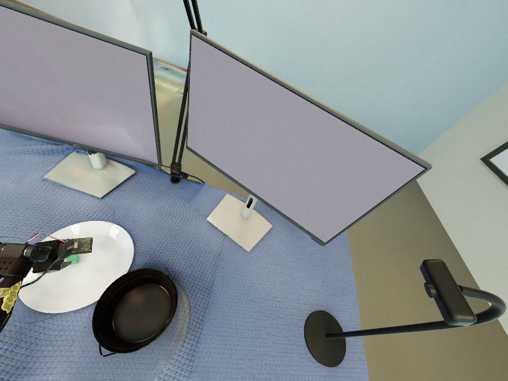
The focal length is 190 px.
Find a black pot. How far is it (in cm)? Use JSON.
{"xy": [129, 319], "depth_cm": 48.6}
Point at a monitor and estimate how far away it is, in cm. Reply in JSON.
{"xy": [45, 59], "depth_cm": 39.7}
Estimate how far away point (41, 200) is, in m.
0.602
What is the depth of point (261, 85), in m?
0.388
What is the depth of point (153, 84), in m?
0.428
